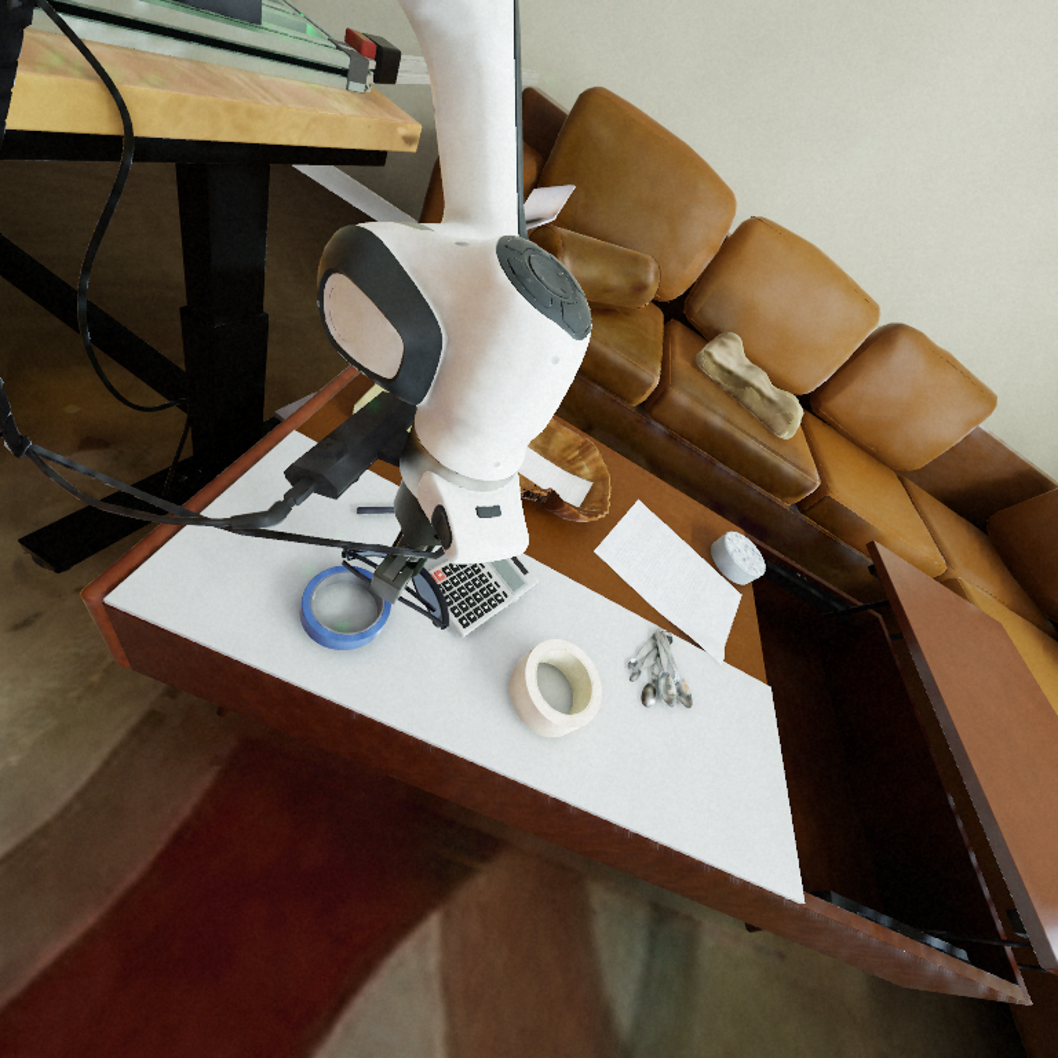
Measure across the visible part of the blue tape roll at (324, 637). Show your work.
Real span ≈ 9.1 cm
Opposite edges: (305, 587), (375, 637)
Span in the image = √((375 - 305)² + (637 - 587)²) = 86 px
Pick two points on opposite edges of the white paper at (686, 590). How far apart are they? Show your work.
Real span ≈ 28.2 cm
Opposite edges: (615, 525), (730, 630)
Span in the image = √((730 - 615)² + (630 - 525)²) = 156 px
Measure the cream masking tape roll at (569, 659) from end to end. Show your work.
Real span ≈ 10.3 cm
Opposite edges: (534, 647), (575, 730)
Span in the image = √((575 - 534)² + (730 - 647)²) = 93 px
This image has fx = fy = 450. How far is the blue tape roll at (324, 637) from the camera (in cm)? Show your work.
Depth = focal length · real span / span in the image = 450 · 9.1 / 86 = 47.6 cm
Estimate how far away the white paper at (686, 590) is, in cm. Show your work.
Depth = focal length · real span / span in the image = 450 · 28.2 / 156 = 81.3 cm
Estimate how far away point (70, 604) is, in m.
0.771
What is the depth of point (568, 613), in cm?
66.2
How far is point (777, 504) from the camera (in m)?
1.561
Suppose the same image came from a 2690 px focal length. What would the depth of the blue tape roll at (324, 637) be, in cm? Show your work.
Depth = focal length · real span / span in the image = 2690 · 9.1 / 86 = 284.6 cm
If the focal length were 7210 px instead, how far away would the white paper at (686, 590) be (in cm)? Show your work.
Depth = focal length · real span / span in the image = 7210 · 28.2 / 156 = 1303.3 cm
